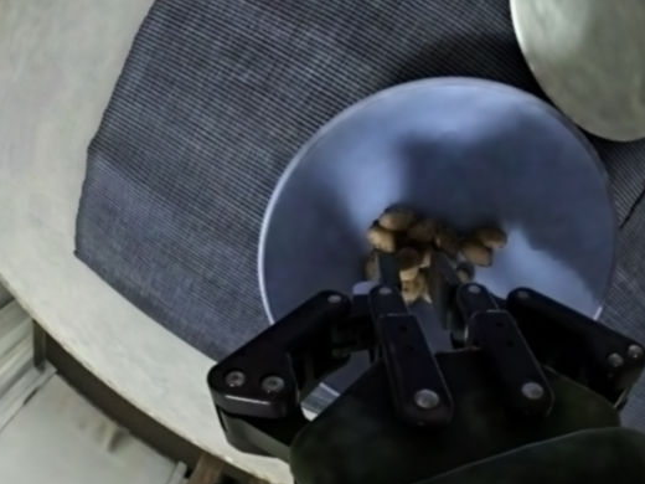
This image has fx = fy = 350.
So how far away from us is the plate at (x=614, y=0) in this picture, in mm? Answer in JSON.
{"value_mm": 116}

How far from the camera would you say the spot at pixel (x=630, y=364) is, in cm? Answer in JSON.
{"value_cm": 6.8}

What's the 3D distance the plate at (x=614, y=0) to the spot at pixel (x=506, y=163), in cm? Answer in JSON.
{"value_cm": 13.5}

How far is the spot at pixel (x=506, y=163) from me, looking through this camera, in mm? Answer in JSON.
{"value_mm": 152}

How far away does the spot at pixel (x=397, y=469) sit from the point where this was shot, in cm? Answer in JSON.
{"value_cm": 5.7}

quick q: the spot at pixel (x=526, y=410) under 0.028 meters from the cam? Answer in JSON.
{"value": false}

